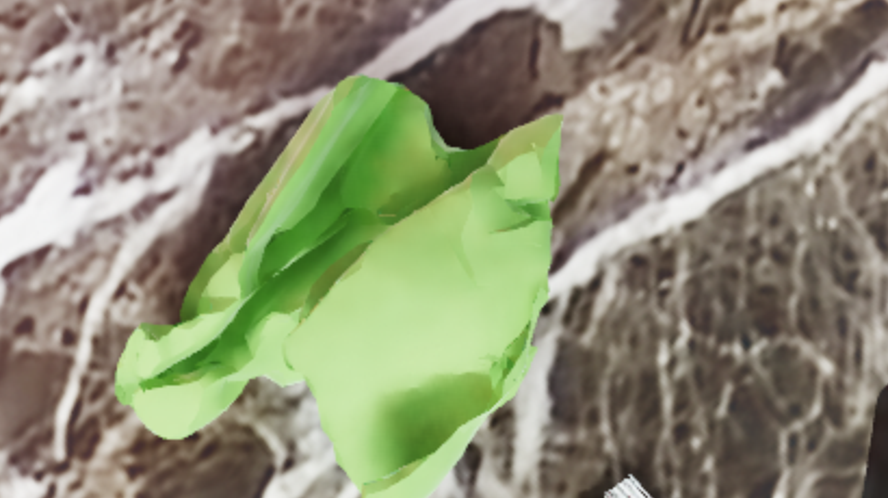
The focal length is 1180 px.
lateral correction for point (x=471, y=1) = right
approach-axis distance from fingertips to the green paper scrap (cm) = 4
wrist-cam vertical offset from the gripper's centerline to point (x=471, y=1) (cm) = 2 up
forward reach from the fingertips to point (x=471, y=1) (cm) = 10
